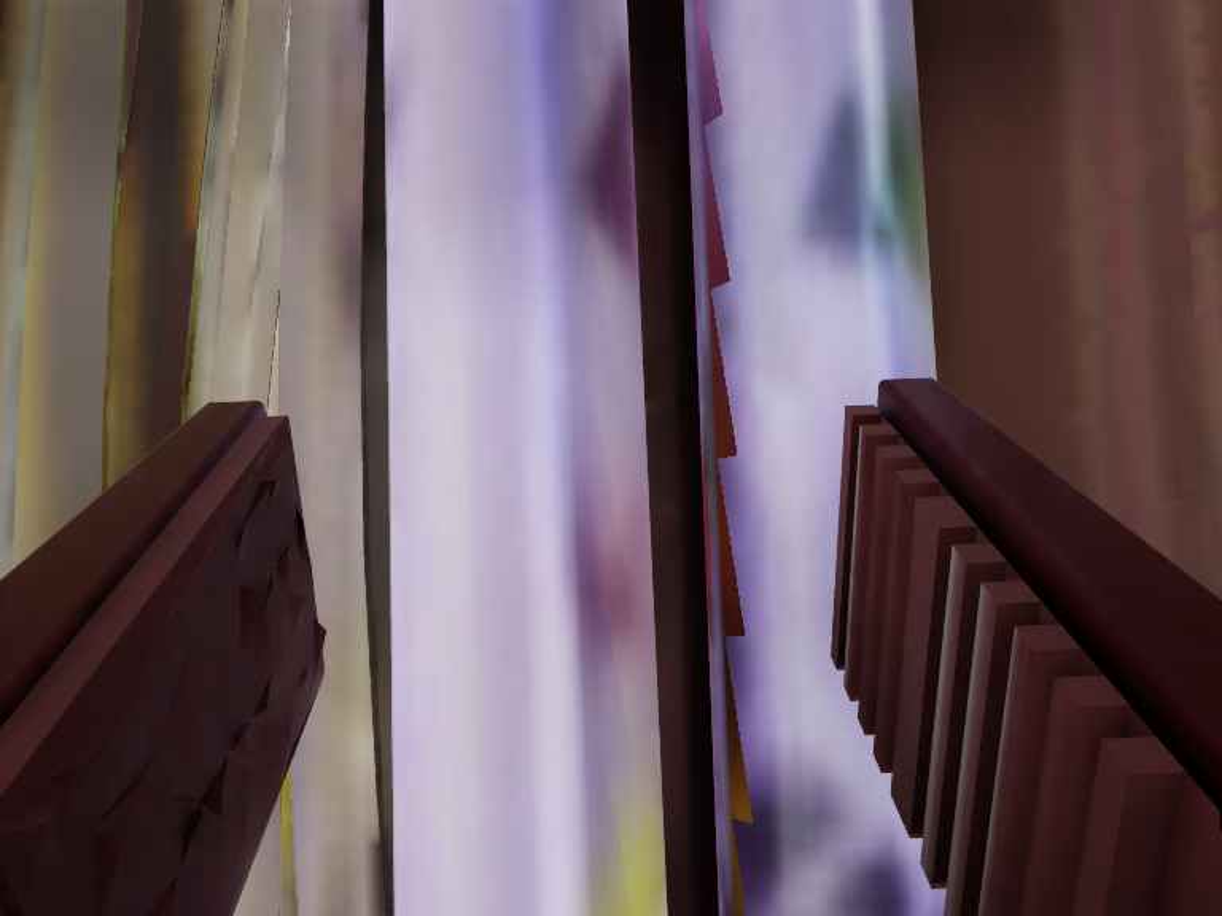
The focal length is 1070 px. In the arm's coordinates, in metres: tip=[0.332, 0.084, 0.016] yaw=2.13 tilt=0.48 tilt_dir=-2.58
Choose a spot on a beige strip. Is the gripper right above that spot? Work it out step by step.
Beige strip: at (75, 58)
Where the gripper would land: (582, 548)
Error right in the image ≈ -0.062 m
Error up in the image ≈ 0.066 m
Image right, in the arm's axes = (cos(yaw), sin(yaw)) = (cos(2.13), sin(2.13)) = (-0.531, 0.848)
Image up, in the arm's axes = (-sin(yaw), cos(yaw)) = (-0.848, -0.531)
Move = error right × image right + error up × image up = -0.062 × (-0.531, 0.848) + 0.066 × (-0.848, -0.531) = (-0.023, -0.088) m
Target = tip + move = (0.332, 0.084) + (-0.023, -0.088) = (0.309, -0.004) m
Length of the move = √((-0.023)² + (-0.088)²) = 0.091 m
Lined up (within 0.02 m)? 0.091 ≥ 0.02, so no
